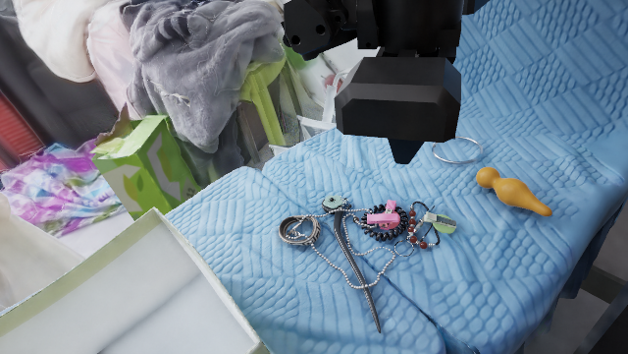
Operator: Check which of the grey blanket @ (192,42) and the black hair stick @ (346,253) is farther from the camera.
Robot: That would be the grey blanket.
Operator: Check which of the spot at pixel (337,228) and the spot at pixel (141,212) is farther from the camera.
Robot: That would be the spot at pixel (141,212).
Operator: Check which of the green hair clip @ (439,223) and the spot at pixel (348,91) is farther from the camera.
Robot: That would be the green hair clip @ (439,223).
Operator: Check which of the spot at pixel (522,192) and the spot at pixel (105,175) is farther from the camera.
Robot: That would be the spot at pixel (105,175).
Operator: Check which of the spot at pixel (131,257) and the pink hair clip @ (378,219) is farther from the camera.
Robot: That would be the pink hair clip @ (378,219).
Operator: the depth at the spot at pixel (195,43)? Use mm.
Robot: About 730 millimetres from the camera.
